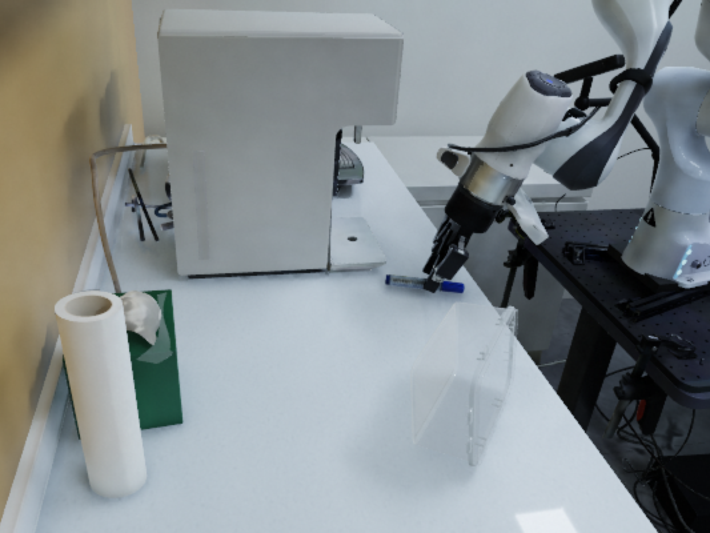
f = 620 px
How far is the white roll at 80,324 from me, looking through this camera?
About 522 millimetres.
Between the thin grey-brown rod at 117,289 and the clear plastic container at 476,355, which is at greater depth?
The thin grey-brown rod.
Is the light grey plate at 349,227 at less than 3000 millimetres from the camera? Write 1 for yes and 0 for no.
1
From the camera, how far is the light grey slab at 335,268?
About 1037 millimetres.
